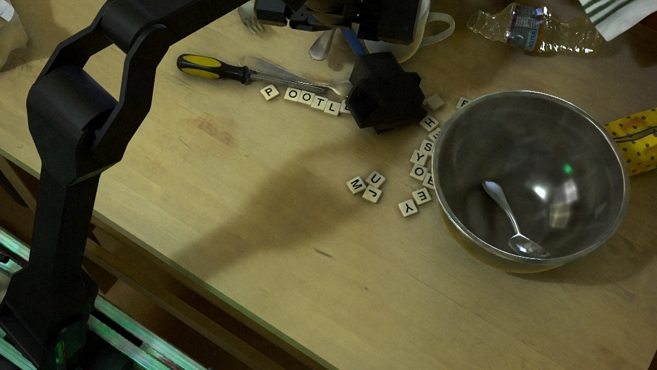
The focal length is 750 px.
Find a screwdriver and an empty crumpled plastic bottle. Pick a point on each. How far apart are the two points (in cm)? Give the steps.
Screwdriver: pixel (205, 65), depth ≈ 99.4 cm
Empty crumpled plastic bottle: pixel (583, 35), depth ≈ 99.6 cm
Difference in the image plane ≈ 50.1 cm
Depth difference = 99.6 - 99.4 = 0.2 cm
Straight-line distance = sqrt(difference in the image plane^2 + depth difference^2) = sqrt(50.1^2 + 0.2^2) = 50.1 cm
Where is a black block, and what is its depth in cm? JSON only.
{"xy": [380, 90], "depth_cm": 93.1}
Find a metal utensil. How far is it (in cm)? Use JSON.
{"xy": [264, 65], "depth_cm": 102.1}
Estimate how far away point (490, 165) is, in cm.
94.7
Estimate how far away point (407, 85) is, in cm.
94.9
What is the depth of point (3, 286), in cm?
94.3
